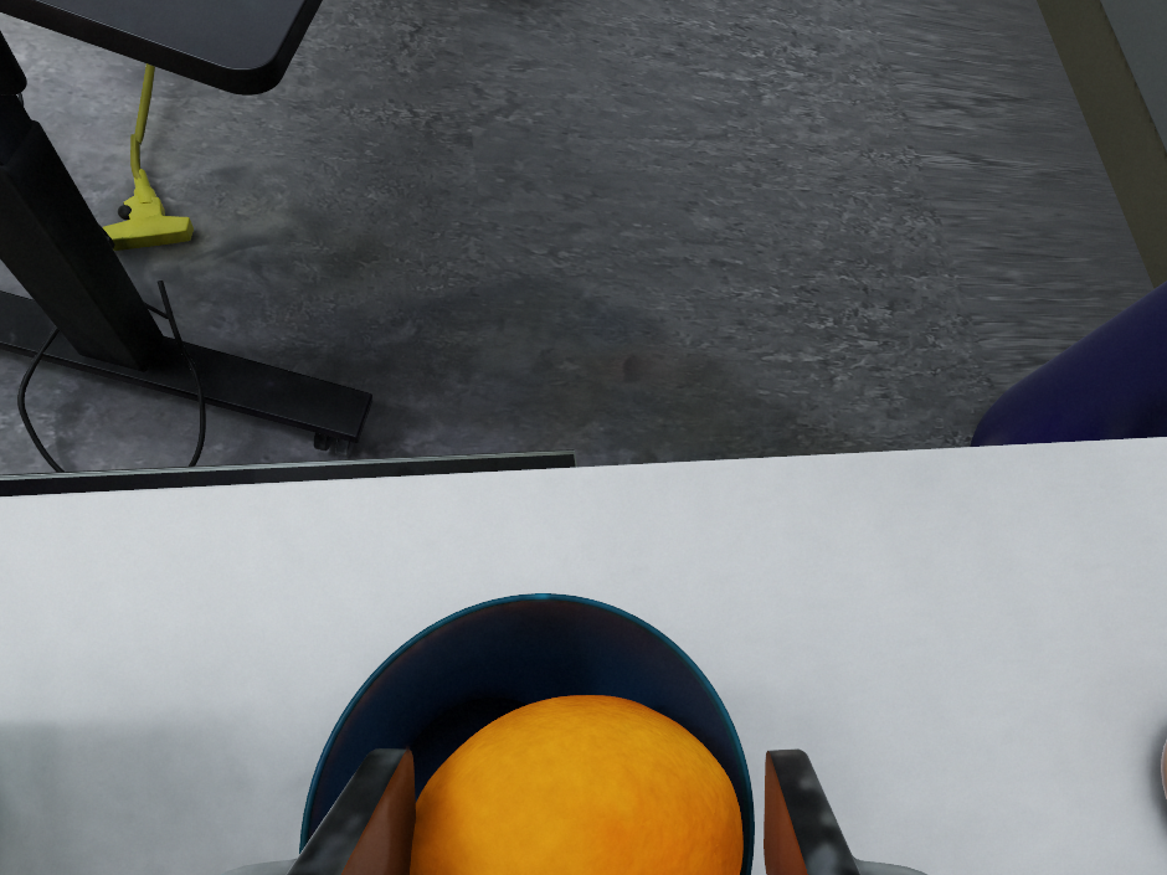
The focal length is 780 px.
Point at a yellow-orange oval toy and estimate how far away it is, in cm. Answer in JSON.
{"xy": [509, 845], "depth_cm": 12.1}
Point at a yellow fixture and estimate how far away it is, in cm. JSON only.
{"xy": [155, 228], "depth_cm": 110.7}
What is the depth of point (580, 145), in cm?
140.8
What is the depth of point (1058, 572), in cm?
28.7
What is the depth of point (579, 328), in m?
1.278
